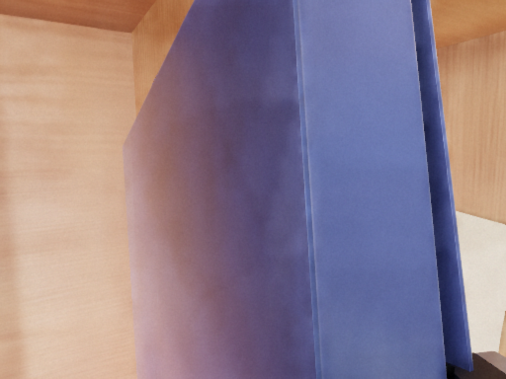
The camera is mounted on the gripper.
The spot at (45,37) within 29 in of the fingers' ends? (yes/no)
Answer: yes
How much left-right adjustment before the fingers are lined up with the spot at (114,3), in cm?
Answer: Close to 13 cm to the left.
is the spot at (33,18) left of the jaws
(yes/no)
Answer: yes
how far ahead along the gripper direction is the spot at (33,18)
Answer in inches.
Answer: Approx. 11 in.
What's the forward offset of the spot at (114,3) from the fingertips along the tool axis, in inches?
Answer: 10 in forward.
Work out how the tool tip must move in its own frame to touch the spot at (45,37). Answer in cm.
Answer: The gripper should go 22 cm to the left, 22 cm up and 30 cm forward.
